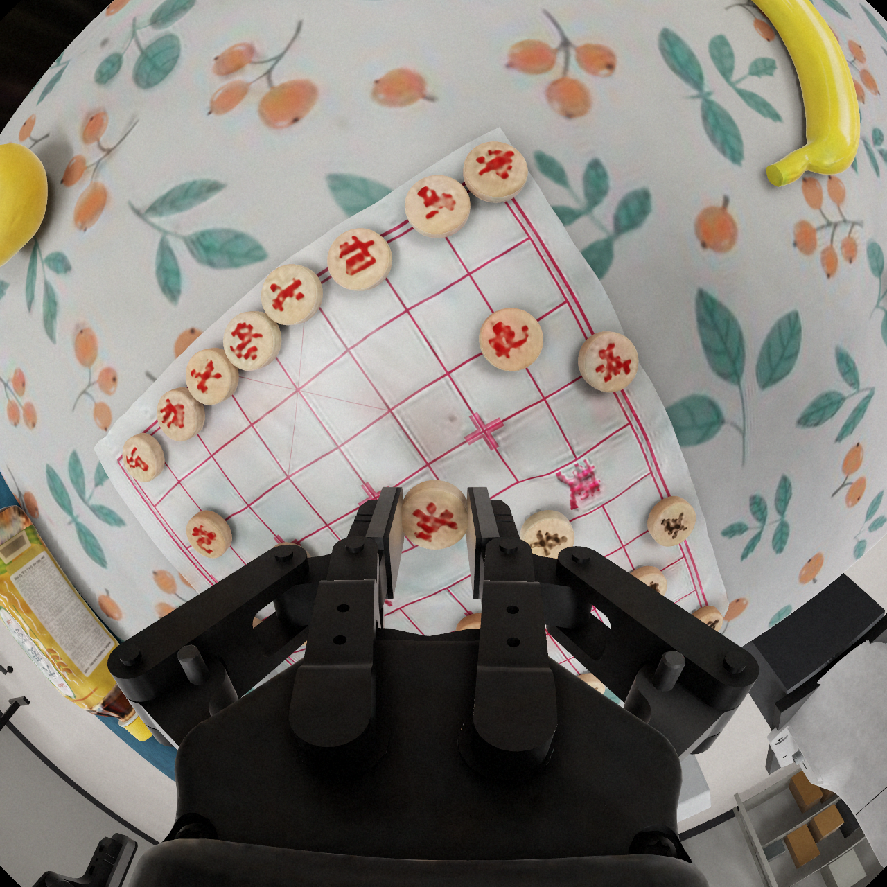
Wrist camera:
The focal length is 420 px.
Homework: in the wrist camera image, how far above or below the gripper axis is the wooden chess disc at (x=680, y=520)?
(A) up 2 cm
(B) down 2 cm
(B) down 2 cm
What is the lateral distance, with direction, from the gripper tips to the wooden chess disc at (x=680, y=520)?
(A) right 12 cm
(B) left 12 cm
(A) right 12 cm
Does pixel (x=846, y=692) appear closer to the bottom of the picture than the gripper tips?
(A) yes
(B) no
(A) yes
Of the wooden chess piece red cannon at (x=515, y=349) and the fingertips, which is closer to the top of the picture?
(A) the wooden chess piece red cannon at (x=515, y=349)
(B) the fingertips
(A) the wooden chess piece red cannon at (x=515, y=349)
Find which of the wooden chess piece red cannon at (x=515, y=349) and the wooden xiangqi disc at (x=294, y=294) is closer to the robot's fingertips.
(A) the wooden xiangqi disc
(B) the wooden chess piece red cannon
(B) the wooden chess piece red cannon
